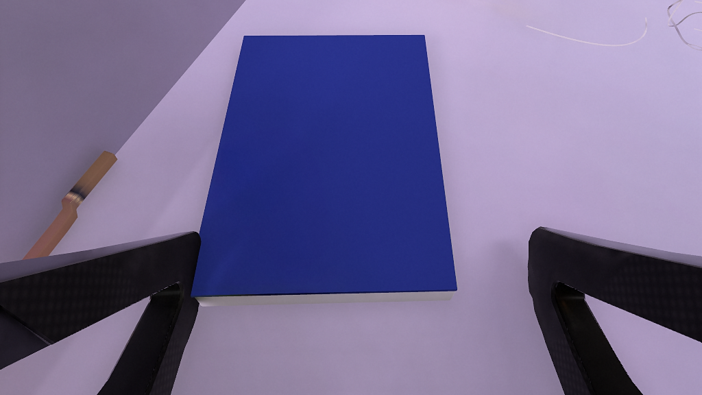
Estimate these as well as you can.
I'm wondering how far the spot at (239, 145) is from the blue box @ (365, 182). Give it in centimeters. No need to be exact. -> Approximately 4cm.
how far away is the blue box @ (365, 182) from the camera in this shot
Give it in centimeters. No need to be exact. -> The depth is 12cm.
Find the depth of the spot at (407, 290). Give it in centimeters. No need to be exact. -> 10cm from the camera.
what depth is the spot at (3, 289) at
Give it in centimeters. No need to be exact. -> 5cm.
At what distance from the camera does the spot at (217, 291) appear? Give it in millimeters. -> Maybe 99mm.
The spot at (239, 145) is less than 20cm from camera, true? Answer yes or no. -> Yes
